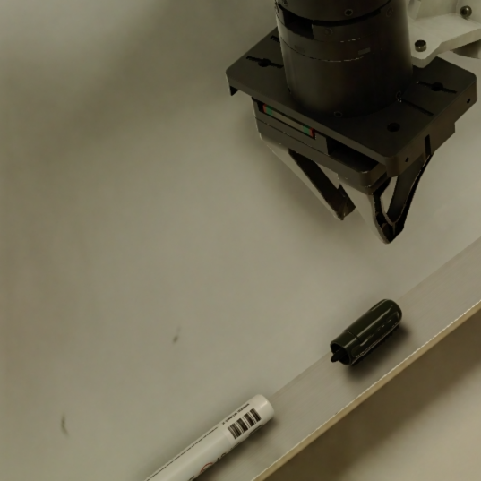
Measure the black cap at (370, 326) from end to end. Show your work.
Physical size: about 4.7 cm
Edge pixels: (331, 361), (397, 304)
Size in the image = sqrt((397 - 331)^2 + (361 - 304)^2) = 87 px
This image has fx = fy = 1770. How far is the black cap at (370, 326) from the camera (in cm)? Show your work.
Depth = focal length * physical size / size in the image = 1770 * 4.7 / 87 = 95.6 cm
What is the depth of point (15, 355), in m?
0.83
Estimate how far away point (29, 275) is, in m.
0.83
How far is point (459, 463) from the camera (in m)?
1.01
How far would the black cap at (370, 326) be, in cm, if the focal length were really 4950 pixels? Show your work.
Depth = focal length * physical size / size in the image = 4950 * 4.7 / 87 = 267.4 cm
